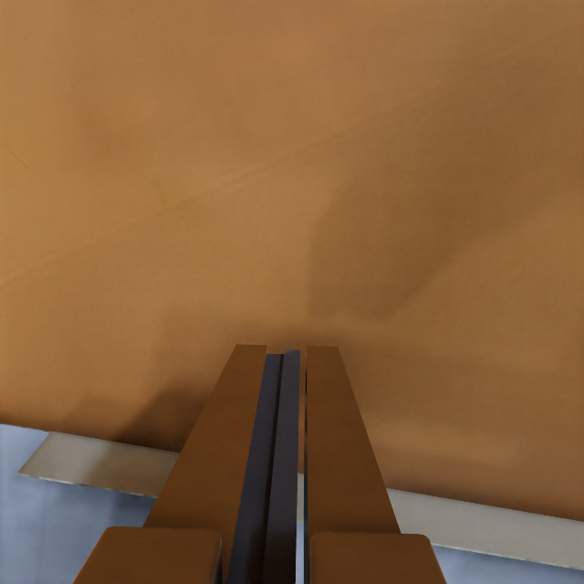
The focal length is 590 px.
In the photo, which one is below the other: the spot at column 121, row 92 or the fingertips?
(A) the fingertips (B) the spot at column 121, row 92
A
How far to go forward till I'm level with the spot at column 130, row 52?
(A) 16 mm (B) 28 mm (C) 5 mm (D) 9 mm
B
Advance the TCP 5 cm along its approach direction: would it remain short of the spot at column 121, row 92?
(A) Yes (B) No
B
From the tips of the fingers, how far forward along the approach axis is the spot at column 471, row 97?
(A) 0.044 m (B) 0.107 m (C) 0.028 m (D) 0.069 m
C
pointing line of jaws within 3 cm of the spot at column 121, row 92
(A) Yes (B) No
B
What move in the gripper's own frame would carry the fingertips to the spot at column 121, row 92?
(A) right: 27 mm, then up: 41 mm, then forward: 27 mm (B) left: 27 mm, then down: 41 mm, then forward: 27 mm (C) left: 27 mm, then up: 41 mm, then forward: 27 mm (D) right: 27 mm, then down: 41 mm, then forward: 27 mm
C
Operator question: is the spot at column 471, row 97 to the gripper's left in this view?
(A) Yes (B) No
B
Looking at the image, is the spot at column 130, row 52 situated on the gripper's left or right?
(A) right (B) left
B
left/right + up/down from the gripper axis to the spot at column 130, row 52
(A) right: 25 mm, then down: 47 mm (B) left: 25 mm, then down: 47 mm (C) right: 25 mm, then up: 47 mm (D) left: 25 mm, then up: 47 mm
D
